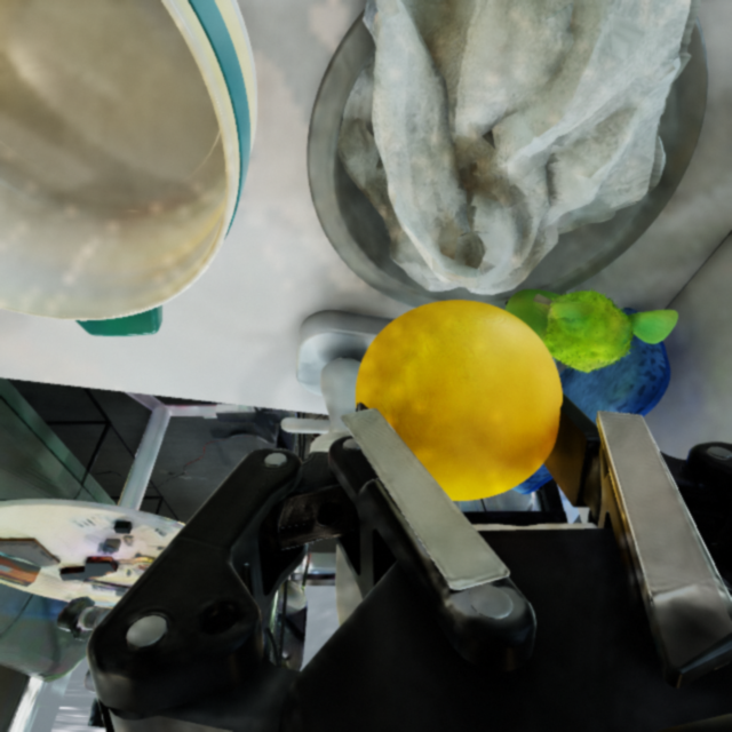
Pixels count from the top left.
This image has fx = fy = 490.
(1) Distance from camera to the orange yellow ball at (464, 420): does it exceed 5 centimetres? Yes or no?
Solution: yes
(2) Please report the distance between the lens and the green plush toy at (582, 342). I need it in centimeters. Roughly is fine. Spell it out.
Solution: twenty-two centimetres
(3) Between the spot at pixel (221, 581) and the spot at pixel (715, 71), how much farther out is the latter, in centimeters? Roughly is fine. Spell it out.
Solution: eleven centimetres
